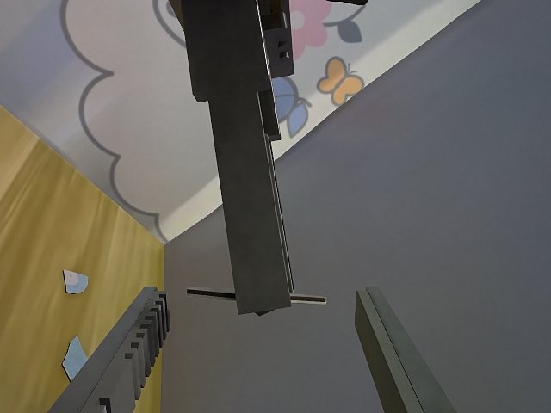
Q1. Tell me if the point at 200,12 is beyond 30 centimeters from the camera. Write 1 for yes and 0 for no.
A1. 0

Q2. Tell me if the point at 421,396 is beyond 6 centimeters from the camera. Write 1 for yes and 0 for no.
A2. 1

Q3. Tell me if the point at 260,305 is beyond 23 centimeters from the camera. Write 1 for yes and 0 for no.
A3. 0

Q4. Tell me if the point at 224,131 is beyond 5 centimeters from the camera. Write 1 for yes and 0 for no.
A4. 1

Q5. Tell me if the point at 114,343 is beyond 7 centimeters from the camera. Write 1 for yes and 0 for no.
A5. 1

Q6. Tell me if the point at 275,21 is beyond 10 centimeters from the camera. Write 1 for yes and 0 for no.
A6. 1

